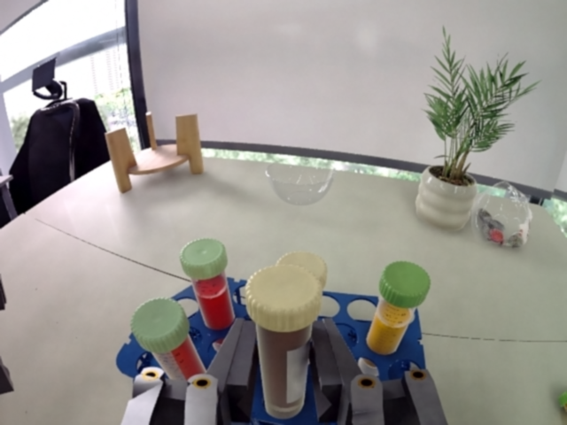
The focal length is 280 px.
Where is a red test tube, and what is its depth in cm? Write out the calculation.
Location: (214, 314)
Endpoints: (198, 305), (230, 297)
Apparent size = √((230 − 198)² + (305 − 297)²) = 33 px
True size ≈ 2.6 cm
Depth = focal length × true size ÷ apparent size = 280 × 2.6 ÷ 33 = 22.1 cm
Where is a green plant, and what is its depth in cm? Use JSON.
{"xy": [440, 198], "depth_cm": 39.2}
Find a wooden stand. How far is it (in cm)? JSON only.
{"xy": [185, 138], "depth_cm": 57.1}
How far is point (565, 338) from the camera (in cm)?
19.9
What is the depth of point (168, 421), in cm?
7.5
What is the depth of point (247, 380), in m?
0.090
